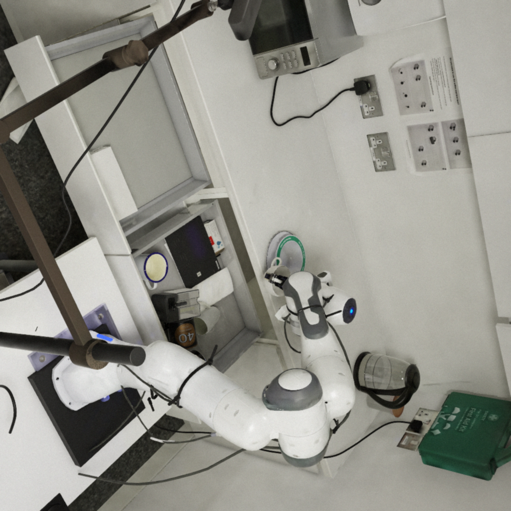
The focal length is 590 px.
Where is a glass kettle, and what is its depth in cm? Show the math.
Pixel: (395, 376)
Edges: (358, 372), (416, 390)
Size in pixels = √((416 − 358)² + (390 − 372)²) = 61 px
Actual size ≈ 23.4 cm
Depth = focal length × actual size ÷ size in pixels = 590 × 23.4 ÷ 61 = 226.3 cm
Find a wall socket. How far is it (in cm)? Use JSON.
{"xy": [365, 105], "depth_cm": 210.9}
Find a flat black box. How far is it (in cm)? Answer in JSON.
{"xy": [190, 241], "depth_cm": 196.4}
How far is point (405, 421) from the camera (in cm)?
243.2
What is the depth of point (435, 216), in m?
2.157
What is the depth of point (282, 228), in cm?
205.8
